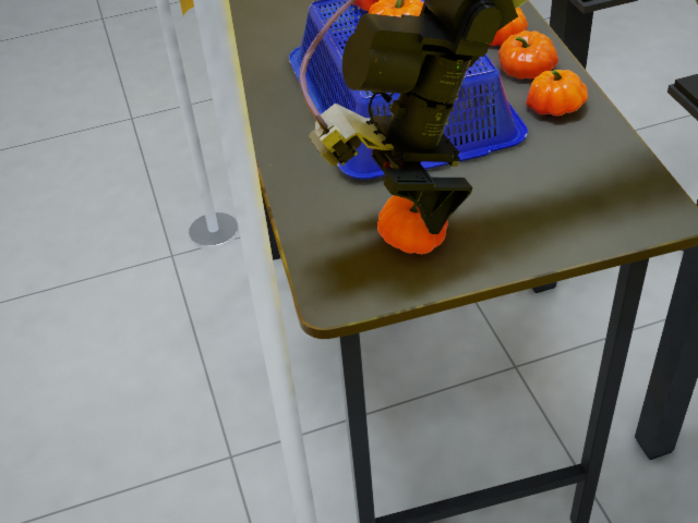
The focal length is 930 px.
Checking the orange pumpkin @ [538, 48] against the spot at pixel [453, 260], the one with less depth is the spot at pixel [453, 260].
From the lens, the spot at pixel [446, 439] is about 6 feet away.
Of the blue plastic basket @ [513, 124] and the spot at pixel [644, 63], the more distant from the viewpoint is the spot at pixel [644, 63].
